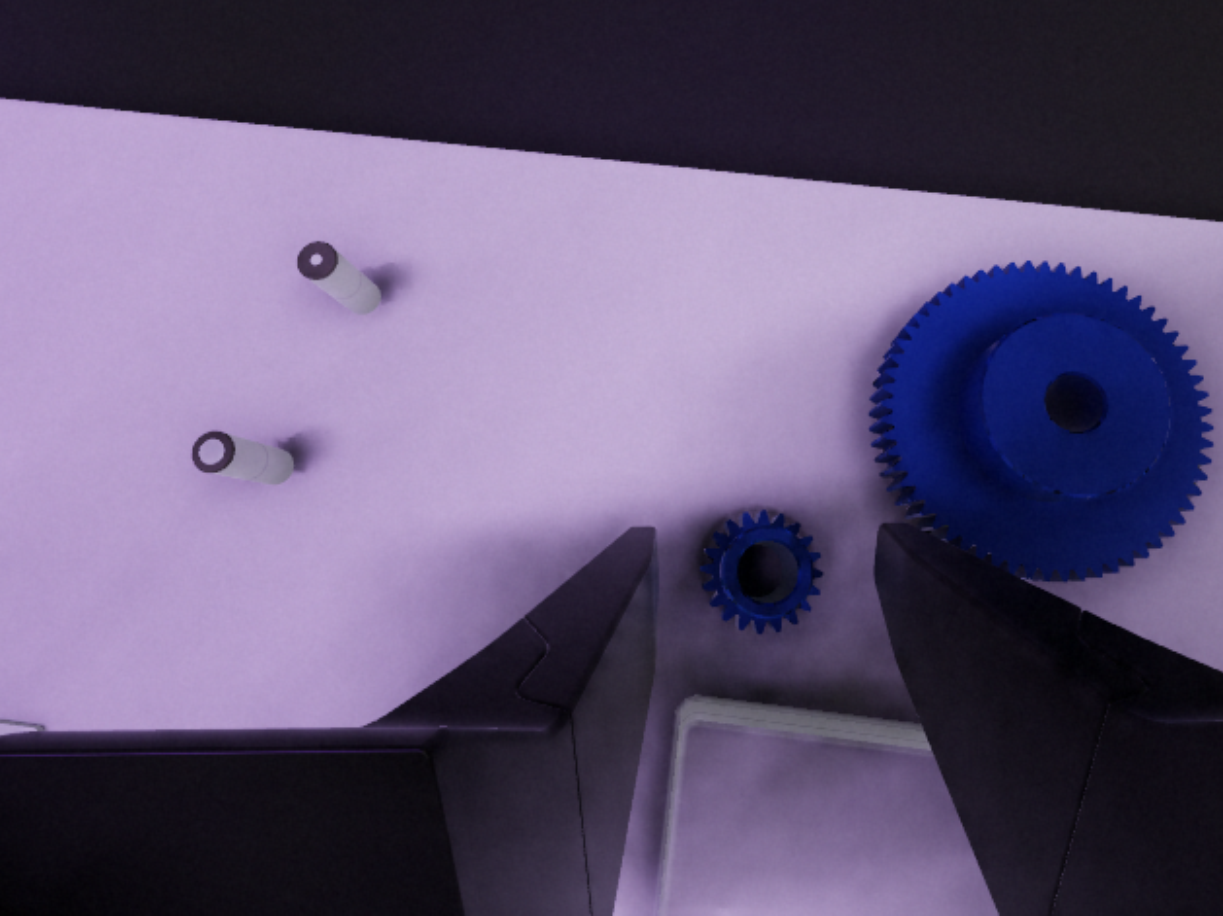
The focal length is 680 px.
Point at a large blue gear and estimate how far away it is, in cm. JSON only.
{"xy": [1002, 424], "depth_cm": 11.9}
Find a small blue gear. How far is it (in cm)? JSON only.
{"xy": [768, 531], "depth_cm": 11.5}
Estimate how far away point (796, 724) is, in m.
0.12
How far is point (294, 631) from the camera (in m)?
0.13
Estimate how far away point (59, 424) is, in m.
0.14
